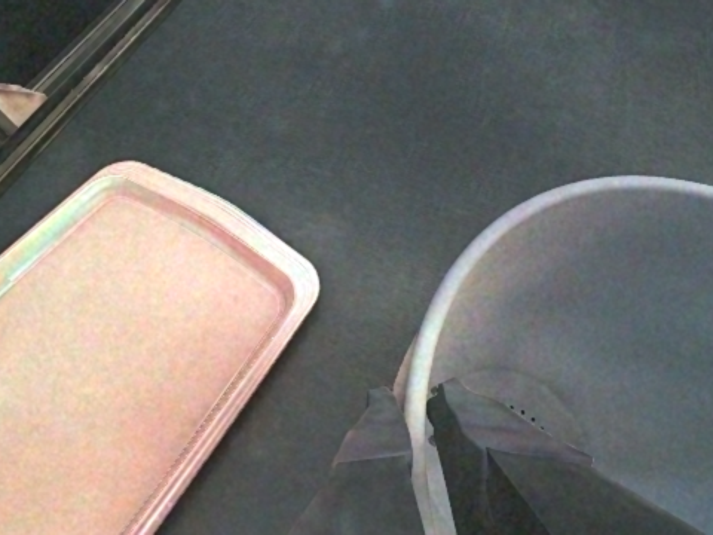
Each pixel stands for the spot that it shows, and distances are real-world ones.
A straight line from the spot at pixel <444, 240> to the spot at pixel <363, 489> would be 0.187 m long.
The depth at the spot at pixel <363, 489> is 0.050 m.
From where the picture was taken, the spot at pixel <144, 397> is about 0.186 m away.
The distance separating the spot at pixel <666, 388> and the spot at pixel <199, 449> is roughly 0.181 m.
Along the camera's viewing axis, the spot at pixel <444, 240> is 0.226 m out.
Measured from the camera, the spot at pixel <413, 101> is 0.271 m away.
